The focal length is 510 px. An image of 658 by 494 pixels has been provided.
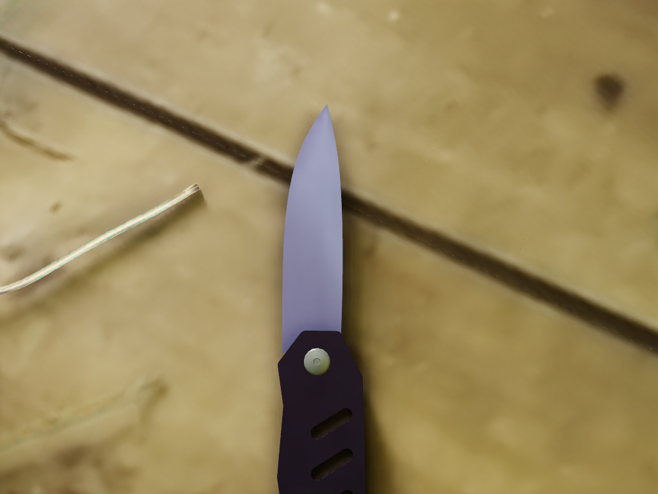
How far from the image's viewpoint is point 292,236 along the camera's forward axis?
4.27 inches

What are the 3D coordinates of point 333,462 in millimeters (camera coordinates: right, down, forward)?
(1, 41, 99)

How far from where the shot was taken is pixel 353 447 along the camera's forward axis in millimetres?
98

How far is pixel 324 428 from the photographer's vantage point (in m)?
0.100

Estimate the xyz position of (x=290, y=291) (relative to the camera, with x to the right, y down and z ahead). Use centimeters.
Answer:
(-0.8, 0.9, 10.6)

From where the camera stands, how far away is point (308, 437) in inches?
3.88

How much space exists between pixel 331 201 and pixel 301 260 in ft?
0.047

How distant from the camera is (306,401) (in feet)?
0.327

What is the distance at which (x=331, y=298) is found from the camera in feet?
0.346

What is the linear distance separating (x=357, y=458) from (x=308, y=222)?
0.156 ft

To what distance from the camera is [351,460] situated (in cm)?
9.8

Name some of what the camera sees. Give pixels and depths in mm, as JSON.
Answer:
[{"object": "dark folding knife", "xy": [333, 400], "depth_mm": 100}]

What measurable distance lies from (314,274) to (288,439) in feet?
0.106

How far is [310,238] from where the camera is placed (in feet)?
0.354
